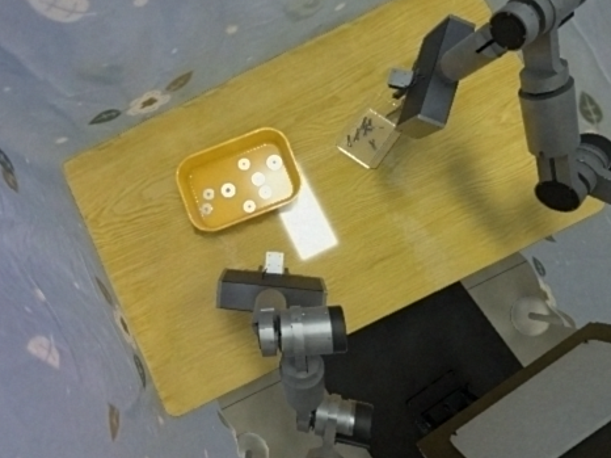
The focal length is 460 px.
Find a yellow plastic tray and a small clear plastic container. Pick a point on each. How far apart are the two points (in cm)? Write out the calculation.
Yellow plastic tray: at (265, 145), depth ≈ 99.7 cm
Small clear plastic container: at (373, 108), depth ≈ 99.0 cm
Gap in the image plane ≈ 24.3 cm
Depth gap = 99.7 - 99.0 = 0.7 cm
Distance = √(gap in the image plane² + depth gap²) = √(24.3² + 0.7²) = 24.3 cm
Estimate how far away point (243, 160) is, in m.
0.995
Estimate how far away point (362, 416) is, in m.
0.697
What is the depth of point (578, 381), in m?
0.509
